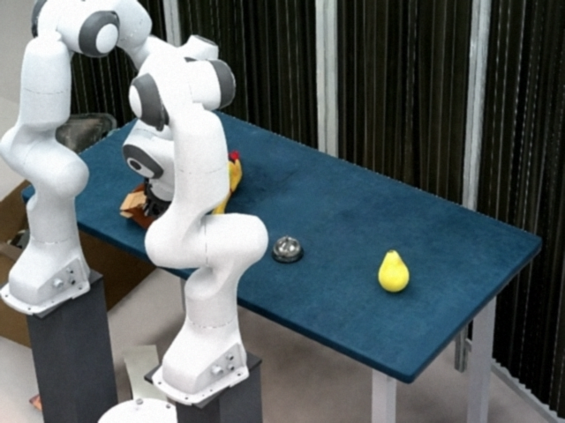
Query: What's the z-distance of the silver dome call bell at pixel x=288, y=249 from the camera?
(A) 17.4 feet
(B) 11.6 feet
(C) 26.1 feet
Result: B
Query: Find the depth of the spot at x=411, y=99.
(A) 12.8 feet
(B) 22.6 feet
Result: A
Query: which of the spot at x=258, y=326 and the spot at x=530, y=234 does the camera see from farther away
(A) the spot at x=530, y=234
(B) the spot at x=258, y=326
Result: B
Query: Taking depth into account, what's the distance between the silver dome call bell at pixel x=288, y=249 and the spot at x=304, y=166?
(A) 2.1 feet
(B) 3.3 feet
(C) 1.4 feet
Result: C
Query: What's the distance to the spot at x=304, y=166 from the camera position?
(A) 12.8 feet
(B) 18.2 feet
(C) 9.0 feet
Result: A
Query: Compare the depth of the spot at x=303, y=127 and the spot at x=561, y=249; which is closer to the camera?
(A) the spot at x=561, y=249
(B) the spot at x=303, y=127
Result: A
Query: From the spot at x=258, y=326, how far is the spot at x=530, y=234?
(A) 6.1 feet
(B) 3.7 feet
Result: B
Query: What distance is there between the spot at x=411, y=99 and the spot at x=303, y=127?
(A) 1.4 feet
(B) 0.8 feet
(C) 2.6 feet
Result: A
